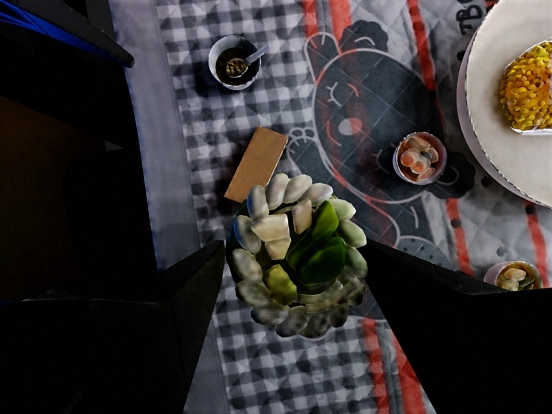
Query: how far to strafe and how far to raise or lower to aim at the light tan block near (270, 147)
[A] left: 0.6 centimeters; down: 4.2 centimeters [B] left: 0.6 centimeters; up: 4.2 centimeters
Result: [B]
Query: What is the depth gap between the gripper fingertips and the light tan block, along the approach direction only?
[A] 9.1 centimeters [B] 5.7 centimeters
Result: [A]
